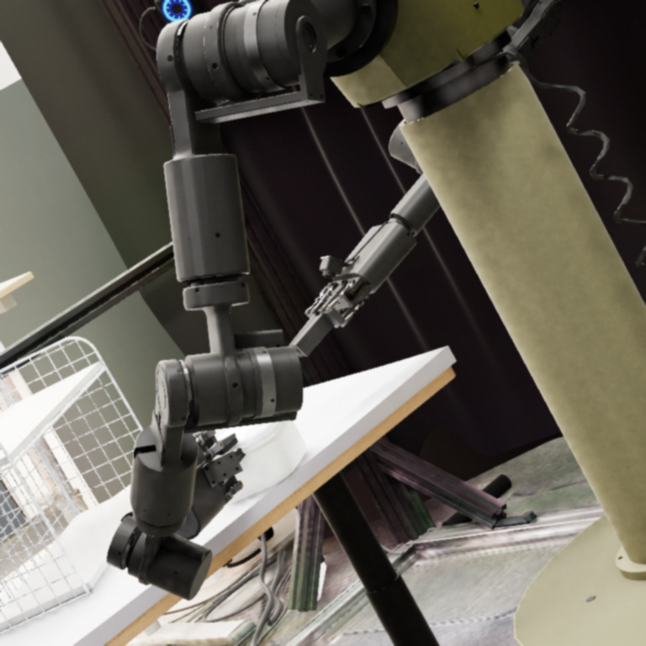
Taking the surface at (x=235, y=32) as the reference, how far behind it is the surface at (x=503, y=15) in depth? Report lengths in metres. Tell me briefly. 0.34m.
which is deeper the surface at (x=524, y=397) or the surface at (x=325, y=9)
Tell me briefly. The surface at (x=524, y=397) sits farther back.
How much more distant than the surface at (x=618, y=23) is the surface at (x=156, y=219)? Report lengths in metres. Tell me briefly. 0.81m more distance.
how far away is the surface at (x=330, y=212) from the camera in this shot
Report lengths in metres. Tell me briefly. Roughly 3.92m from the viewpoint.
